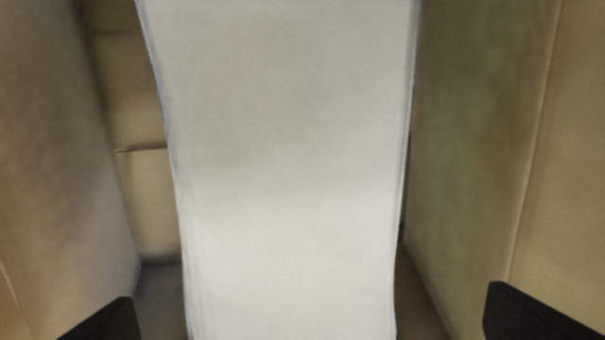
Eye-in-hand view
1. How big a vertical shift, in the gripper frame, aims the gripper at the spot at pixel <558, 91>, in centimeters?
4.3 up
2. What's the camera depth reading for the spot at pixel <207, 161>, in centimeters?
16.8
3. What is the lateral distance, with direction, from the gripper tips to the spot at pixel <154, 42>, in centimeters?
4.5 left
4. What forward distance along the gripper's axis separates the fingertips from the spot at pixel <154, 42>, in centimeters?
6.0
